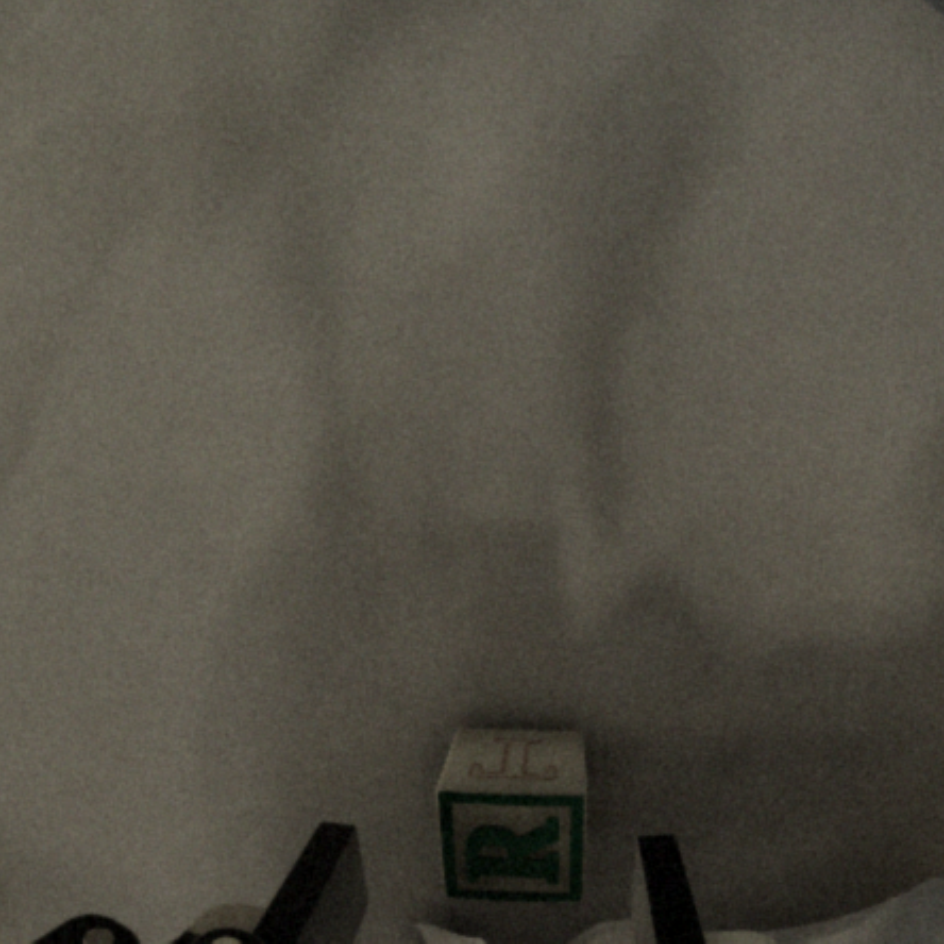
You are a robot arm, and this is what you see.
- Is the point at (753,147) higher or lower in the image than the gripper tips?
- higher
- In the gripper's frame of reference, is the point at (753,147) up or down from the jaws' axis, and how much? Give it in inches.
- up by 6.0 inches
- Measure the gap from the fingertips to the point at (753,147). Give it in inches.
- 6.6 inches
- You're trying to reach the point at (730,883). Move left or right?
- right
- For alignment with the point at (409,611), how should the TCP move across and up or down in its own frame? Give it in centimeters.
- left by 2.3 centimeters, up by 4.3 centimeters
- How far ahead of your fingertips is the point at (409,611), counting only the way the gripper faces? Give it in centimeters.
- 3.7 centimeters
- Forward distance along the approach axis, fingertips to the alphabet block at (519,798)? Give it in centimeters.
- 0.6 centimeters
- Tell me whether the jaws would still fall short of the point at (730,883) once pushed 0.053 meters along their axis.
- no
